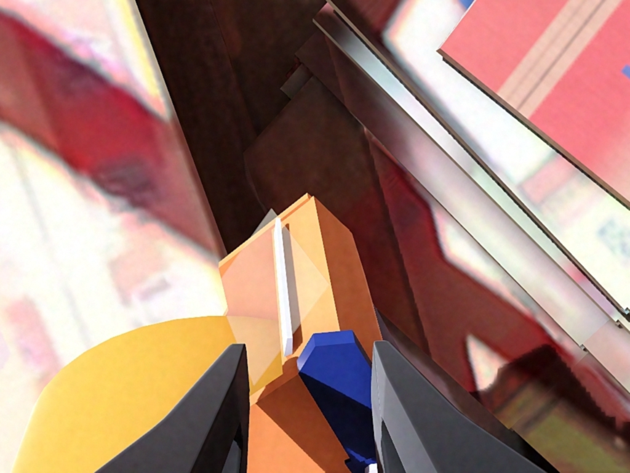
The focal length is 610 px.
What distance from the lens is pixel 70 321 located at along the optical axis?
245mm

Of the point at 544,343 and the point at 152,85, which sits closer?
the point at 152,85

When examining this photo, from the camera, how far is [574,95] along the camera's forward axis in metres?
0.29

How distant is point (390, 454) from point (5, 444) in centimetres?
21.4

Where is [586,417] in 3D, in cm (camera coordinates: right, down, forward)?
(18.4, 12.3, 41.2)

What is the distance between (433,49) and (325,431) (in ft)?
0.74

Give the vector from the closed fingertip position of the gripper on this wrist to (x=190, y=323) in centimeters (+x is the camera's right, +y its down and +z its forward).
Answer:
(-3.6, 0.0, 6.4)

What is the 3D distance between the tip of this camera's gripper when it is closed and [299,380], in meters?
0.007

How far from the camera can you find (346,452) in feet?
0.44

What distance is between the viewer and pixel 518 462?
6.8 cm

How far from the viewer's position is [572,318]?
0.39 meters

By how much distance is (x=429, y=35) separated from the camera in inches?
11.98

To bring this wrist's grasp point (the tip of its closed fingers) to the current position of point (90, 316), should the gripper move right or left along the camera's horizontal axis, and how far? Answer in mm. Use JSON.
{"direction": "left", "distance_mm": 89}

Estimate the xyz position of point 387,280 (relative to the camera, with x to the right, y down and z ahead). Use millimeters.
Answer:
(48, 29, 399)

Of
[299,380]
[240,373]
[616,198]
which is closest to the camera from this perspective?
[240,373]

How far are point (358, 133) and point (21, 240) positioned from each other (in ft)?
0.70

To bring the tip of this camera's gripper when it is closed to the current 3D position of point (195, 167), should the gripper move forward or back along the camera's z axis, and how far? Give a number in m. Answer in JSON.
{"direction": "forward", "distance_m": 0.117}

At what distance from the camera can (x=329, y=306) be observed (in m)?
0.13

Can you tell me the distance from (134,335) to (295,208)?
0.205 ft

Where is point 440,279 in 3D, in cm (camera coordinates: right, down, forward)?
(8.2, 2.8, 39.9)

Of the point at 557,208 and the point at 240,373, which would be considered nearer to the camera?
the point at 240,373

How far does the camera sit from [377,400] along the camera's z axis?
0.11 m

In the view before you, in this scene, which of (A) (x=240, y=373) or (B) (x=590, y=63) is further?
(B) (x=590, y=63)

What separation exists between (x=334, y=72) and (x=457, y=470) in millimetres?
323

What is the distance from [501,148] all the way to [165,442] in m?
0.27

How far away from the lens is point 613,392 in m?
0.41

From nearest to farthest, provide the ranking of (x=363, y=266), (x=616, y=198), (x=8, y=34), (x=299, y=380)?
(x=299, y=380) < (x=8, y=34) < (x=616, y=198) < (x=363, y=266)
